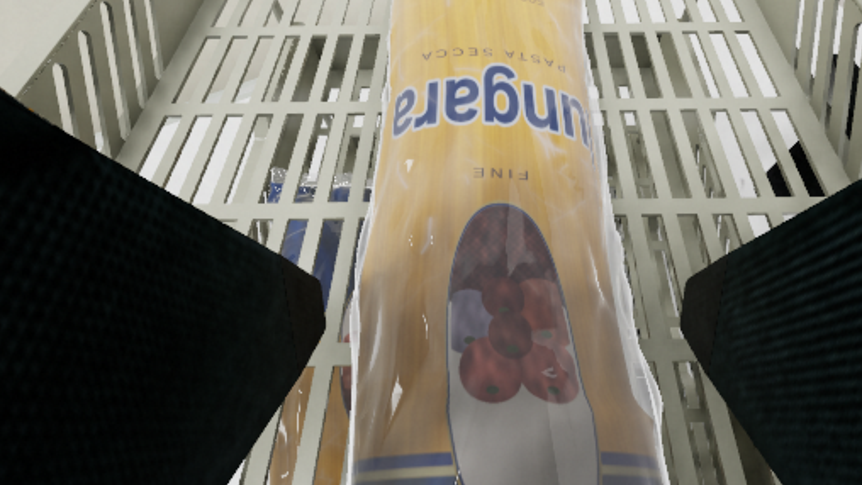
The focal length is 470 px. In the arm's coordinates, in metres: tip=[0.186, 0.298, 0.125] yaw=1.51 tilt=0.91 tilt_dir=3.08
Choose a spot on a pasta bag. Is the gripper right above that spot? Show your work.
Pasta bag: pixel (474, 187)
Where the gripper would land: (498, 310)
Offset right in the image ≈ -0.006 m
Offset up in the image ≈ 0.015 m
Image right, in the arm's axes = (cos(yaw), sin(yaw)) = (cos(1.51), sin(1.51)) = (0.061, 0.998)
Image up, in the arm's axes = (-sin(yaw), cos(yaw)) = (-0.998, 0.061)
Move = offset right × image right + offset up × image up = -0.006 × (0.061, 0.998) + 0.015 × (-0.998, 0.061) = (-0.015, -0.005) m
New position = tip + move = (0.186, 0.298) + (-0.015, -0.005) = (0.171, 0.293) m
Length of the move = √((-0.015)² + (-0.005)²) = 0.016 m
Lined up (within 0.02 m)? 0.016 < 0.02, so yes
